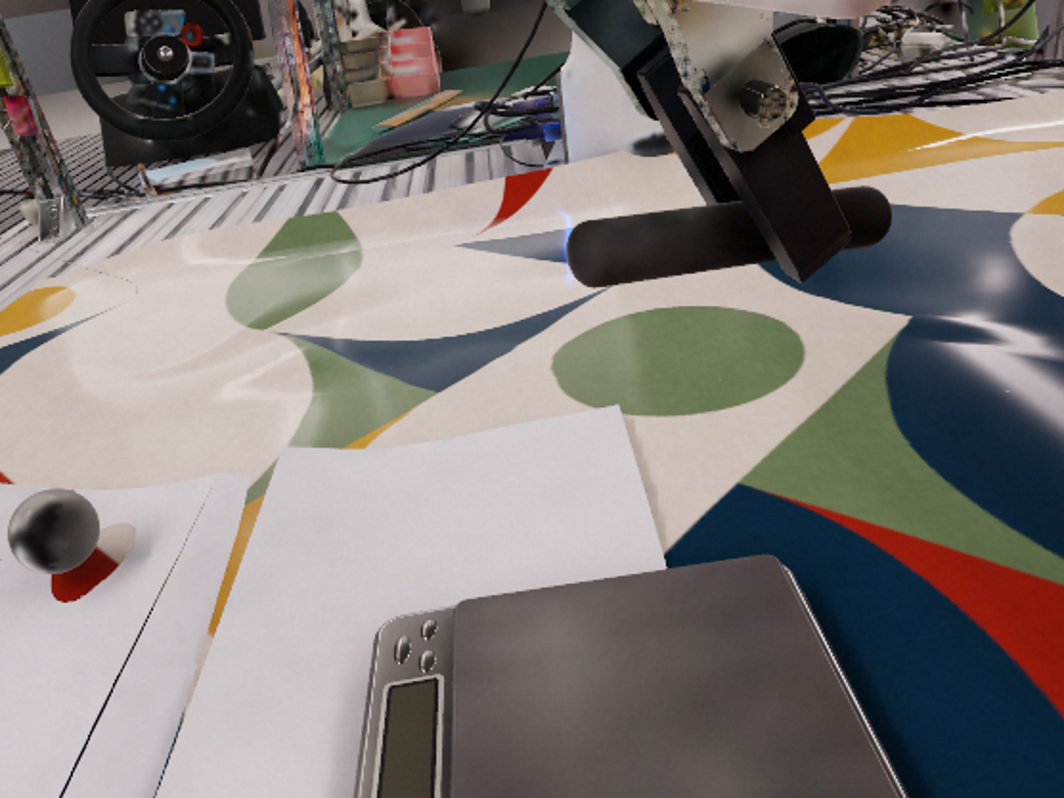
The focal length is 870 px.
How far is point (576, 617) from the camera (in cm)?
24.9
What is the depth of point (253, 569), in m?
0.310
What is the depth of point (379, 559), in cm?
31.4
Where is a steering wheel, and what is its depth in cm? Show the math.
Position in the image: (201, 102)
Endpoints: (82, 96), (252, 38)
Size in the image = √((252 - 82)² + (96 - 38)²) = 180 px
Physical size ≈ 25.4 cm
Distance from the camera = focal length × physical size / size in the image = 870 × 25.4 / 180 = 122.8 cm
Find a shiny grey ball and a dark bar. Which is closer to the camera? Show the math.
Shiny grey ball: at (52, 540), depth ≈ 31.4 cm
Dark bar: at (666, 230), depth ≈ 20.2 cm
Depths: 20.2 < 31.4
Closer: dark bar
